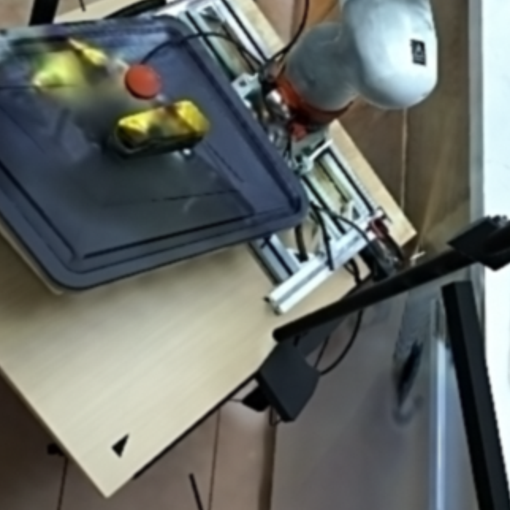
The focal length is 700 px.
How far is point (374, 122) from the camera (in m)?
1.54
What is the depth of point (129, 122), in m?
0.79
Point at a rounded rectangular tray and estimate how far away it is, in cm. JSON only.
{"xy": [37, 98], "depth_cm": 80.2}
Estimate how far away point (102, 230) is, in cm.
80.5
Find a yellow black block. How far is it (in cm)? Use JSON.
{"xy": [159, 135], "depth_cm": 80.9}
